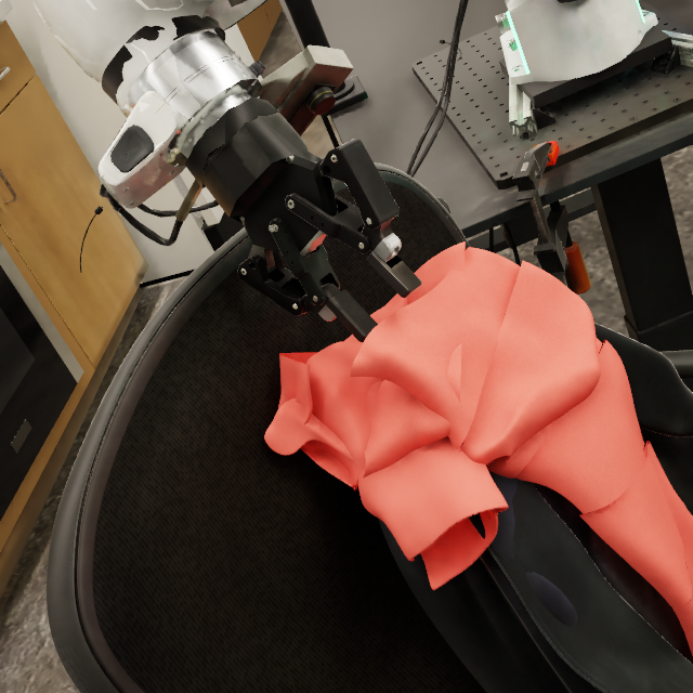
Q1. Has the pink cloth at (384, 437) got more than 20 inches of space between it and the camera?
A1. Yes.

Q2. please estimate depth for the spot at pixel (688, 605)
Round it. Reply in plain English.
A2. The camera is 29 inches from the spot at pixel (688, 605).

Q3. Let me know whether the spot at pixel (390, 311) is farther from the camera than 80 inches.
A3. No.

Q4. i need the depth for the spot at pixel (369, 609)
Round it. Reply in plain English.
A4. 31 inches, roughly.

